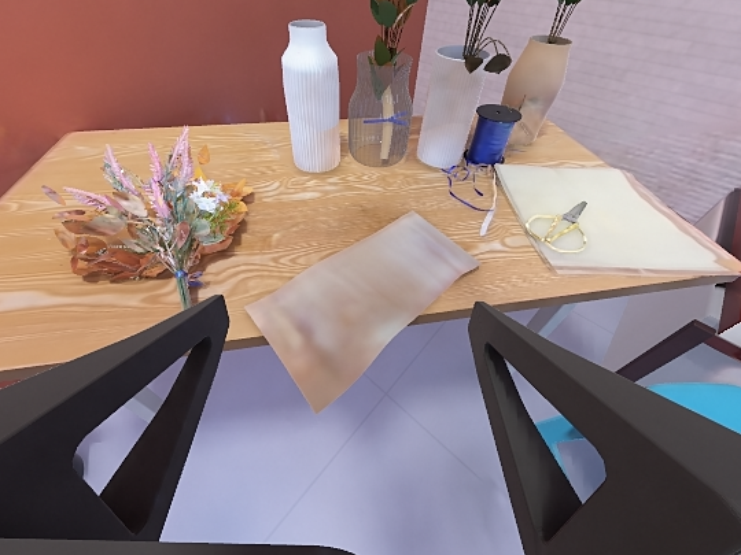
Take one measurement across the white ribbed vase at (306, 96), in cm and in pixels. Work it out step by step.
Actual size ≈ 9.3 cm
Edge pixels: (285, 98), (338, 94)
Size in pixels = √((338 − 285)² + (98 − 94)²) = 53 px
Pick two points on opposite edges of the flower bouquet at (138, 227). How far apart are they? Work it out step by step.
Actual size ≈ 20.5 cm
Edge pixels: (109, 275), (188, 148)
Size in pixels = √((188 − 109)² + (275 − 148)²) = 150 px
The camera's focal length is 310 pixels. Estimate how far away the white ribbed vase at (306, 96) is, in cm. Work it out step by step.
Depth = focal length × actual size / size in pixels = 310 × 9.3 / 53 = 54.4 cm
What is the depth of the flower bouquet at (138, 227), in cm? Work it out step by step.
Depth = focal length × actual size / size in pixels = 310 × 20.5 / 150 = 42.4 cm
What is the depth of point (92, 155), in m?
0.661
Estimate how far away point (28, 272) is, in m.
0.442
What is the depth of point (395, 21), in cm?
50.2
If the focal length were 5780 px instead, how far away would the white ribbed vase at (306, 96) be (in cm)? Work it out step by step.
Depth = focal length × actual size / size in pixels = 5780 × 9.3 / 53 = 1014.2 cm
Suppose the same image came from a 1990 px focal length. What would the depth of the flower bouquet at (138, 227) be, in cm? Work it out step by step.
Depth = focal length × actual size / size in pixels = 1990 × 20.5 / 150 = 272.0 cm
